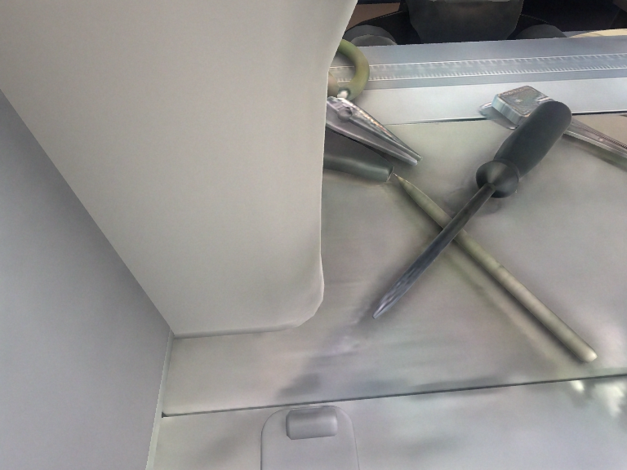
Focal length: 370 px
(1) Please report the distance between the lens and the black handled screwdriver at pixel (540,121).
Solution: about 218 mm
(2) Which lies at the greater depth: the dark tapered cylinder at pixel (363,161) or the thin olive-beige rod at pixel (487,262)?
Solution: the dark tapered cylinder
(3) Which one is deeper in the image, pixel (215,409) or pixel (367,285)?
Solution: pixel (367,285)
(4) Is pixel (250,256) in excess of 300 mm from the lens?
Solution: no
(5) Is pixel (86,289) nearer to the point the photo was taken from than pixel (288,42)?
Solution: no
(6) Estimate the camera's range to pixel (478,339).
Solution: about 159 mm
